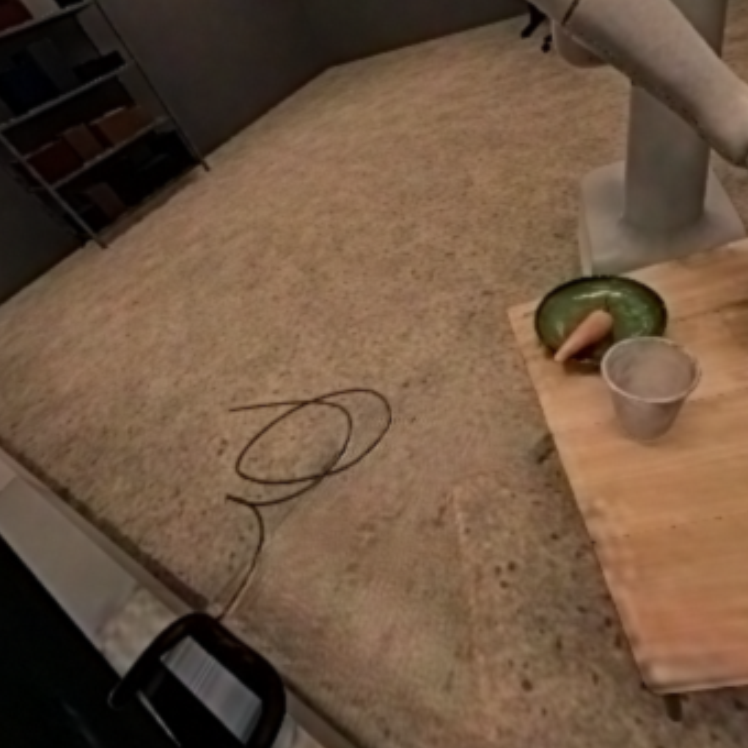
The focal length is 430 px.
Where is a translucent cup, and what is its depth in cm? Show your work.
Pixel: (661, 383)
Edges: (618, 424), (668, 340)
Span in pixels = √((668 − 618)² + (424 − 340)²) = 98 px
Real span ≈ 12.6 cm
Distance = focal length × real span / span in pixels = 430 × 12.6 / 98 = 55.3 cm
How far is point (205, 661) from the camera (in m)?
0.543
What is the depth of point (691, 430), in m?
0.571
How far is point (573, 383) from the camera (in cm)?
67.8
